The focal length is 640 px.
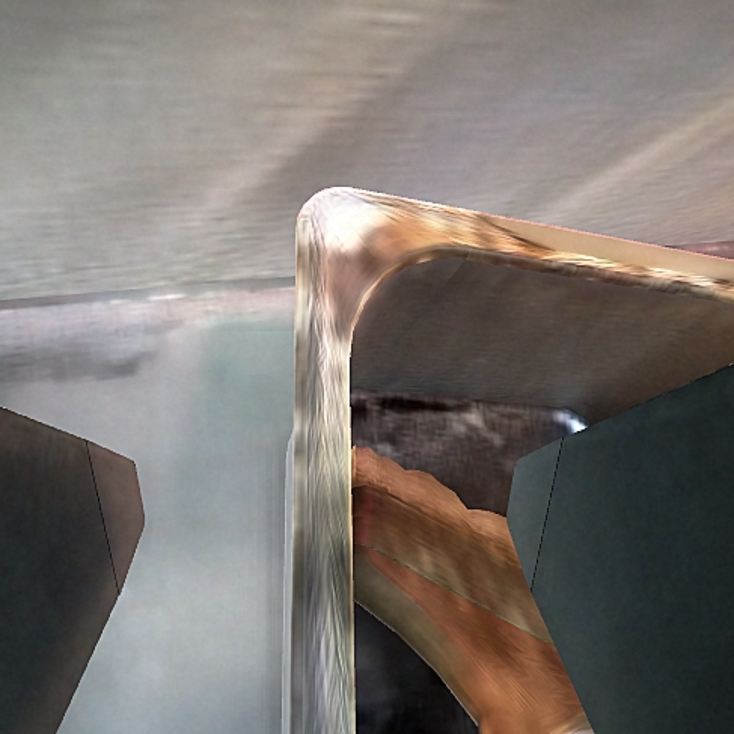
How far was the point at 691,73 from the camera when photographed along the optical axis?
0.176 m

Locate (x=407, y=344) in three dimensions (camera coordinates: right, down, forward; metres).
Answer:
(0.012, -0.007, 0.190)

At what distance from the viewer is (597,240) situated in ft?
0.548

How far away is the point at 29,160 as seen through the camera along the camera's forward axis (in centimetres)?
13.9

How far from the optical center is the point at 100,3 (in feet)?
0.355

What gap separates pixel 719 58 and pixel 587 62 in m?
0.041

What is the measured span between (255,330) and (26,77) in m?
0.125

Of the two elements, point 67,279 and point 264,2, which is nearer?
point 264,2

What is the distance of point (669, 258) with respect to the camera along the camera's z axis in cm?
17.4

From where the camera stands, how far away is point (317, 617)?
111 millimetres

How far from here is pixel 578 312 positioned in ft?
0.588

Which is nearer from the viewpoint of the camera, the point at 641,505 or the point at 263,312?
the point at 641,505

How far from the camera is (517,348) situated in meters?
0.197

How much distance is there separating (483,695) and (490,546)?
0.055 metres

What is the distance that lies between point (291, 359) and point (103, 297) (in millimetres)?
69

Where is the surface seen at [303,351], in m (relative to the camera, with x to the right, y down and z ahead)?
(-0.013, -0.003, 0.128)

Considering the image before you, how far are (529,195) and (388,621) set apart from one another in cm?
14.4

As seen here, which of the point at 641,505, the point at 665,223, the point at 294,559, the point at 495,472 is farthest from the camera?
the point at 665,223

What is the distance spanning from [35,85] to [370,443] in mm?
136

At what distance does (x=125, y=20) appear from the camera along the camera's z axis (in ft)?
0.370

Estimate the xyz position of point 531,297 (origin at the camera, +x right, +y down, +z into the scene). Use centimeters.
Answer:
(4.3, -1.8, 17.0)

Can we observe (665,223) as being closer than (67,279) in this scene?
No

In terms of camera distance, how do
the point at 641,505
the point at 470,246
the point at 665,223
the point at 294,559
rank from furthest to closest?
1. the point at 665,223
2. the point at 470,246
3. the point at 294,559
4. the point at 641,505
